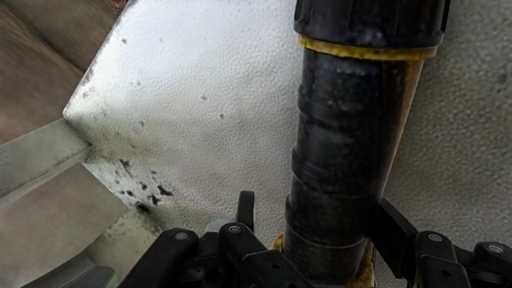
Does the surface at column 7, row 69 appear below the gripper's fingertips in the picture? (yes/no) No
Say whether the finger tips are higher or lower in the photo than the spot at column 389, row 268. Higher
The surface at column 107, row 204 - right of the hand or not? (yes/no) No
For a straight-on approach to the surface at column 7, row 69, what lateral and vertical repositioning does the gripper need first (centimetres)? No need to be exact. Left by 28 cm; up by 6 cm
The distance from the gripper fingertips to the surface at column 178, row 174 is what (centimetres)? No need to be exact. About 11 cm
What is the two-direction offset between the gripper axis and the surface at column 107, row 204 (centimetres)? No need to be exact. Left by 18 cm; down by 7 cm
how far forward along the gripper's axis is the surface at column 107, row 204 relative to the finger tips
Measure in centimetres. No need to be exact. About 16 cm
